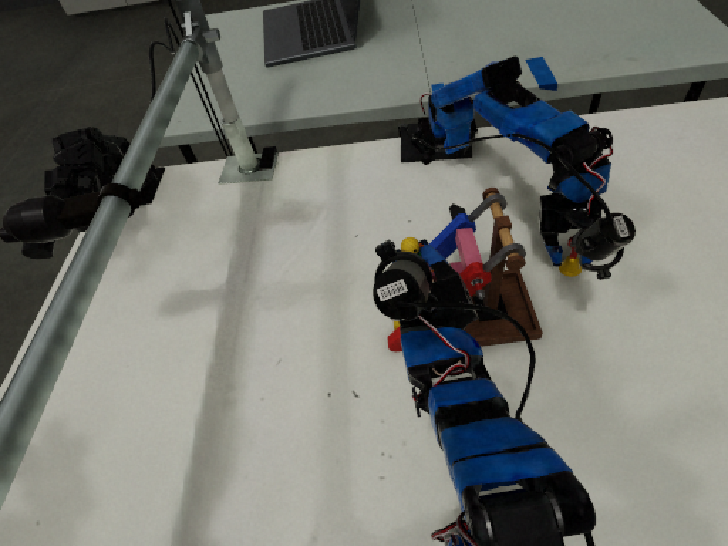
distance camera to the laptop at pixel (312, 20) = 46 inches
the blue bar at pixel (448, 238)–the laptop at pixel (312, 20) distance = 37 inches
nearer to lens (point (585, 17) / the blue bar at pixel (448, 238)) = The blue bar at pixel (448, 238)
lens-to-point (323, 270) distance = 26 inches
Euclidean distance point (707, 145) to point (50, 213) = 35 inches
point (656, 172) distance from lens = 27 inches
